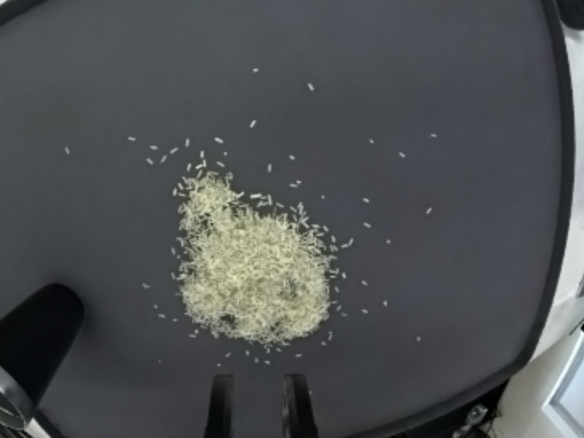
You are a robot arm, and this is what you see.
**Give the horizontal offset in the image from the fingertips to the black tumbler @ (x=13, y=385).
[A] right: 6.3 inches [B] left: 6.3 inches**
B

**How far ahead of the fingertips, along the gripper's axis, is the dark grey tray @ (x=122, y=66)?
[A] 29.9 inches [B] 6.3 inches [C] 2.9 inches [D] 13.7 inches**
B

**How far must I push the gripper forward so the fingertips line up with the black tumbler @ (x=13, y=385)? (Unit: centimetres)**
2.4 centimetres.

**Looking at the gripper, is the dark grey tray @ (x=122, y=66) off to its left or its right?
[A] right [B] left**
B

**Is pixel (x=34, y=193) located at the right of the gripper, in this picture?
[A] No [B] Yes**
A

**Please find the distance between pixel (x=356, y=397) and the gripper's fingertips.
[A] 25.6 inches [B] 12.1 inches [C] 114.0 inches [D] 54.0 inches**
B

